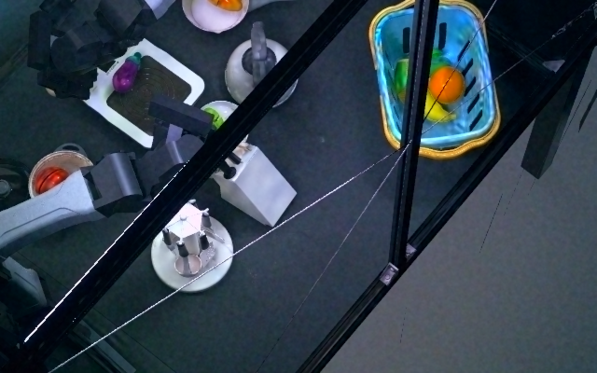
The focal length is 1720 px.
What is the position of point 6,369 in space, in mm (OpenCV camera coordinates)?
(-255, 160, 1503)

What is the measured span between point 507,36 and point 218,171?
572 millimetres

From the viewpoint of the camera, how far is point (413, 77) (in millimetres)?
2077

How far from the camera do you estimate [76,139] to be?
2.949m

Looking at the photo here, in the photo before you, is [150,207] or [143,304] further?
[143,304]

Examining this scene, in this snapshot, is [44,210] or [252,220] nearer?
[44,210]

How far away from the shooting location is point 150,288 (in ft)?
9.388

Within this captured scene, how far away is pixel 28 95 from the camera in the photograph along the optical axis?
2.977 meters

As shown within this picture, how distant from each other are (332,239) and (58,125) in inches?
20.22

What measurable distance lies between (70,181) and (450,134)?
79.3 cm

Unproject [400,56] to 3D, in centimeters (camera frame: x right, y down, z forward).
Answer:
(17.7, -22.5, 298.0)

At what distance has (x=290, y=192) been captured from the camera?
287.7 cm

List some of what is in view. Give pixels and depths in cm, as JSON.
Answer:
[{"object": "purple eggplant", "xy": [121, 80], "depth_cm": 291.3}, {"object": "toy ladle", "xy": [186, 261], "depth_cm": 277.3}, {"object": "green toy food", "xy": [400, 78], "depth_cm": 291.7}, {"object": "toy knife block", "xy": [261, 185], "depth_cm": 282.3}]

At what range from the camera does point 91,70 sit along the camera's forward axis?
2.843 m

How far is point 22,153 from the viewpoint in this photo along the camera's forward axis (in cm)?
294.3

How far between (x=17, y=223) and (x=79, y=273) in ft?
1.574

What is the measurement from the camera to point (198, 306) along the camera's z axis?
2850mm

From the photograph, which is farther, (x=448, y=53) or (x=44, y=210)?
(x=448, y=53)
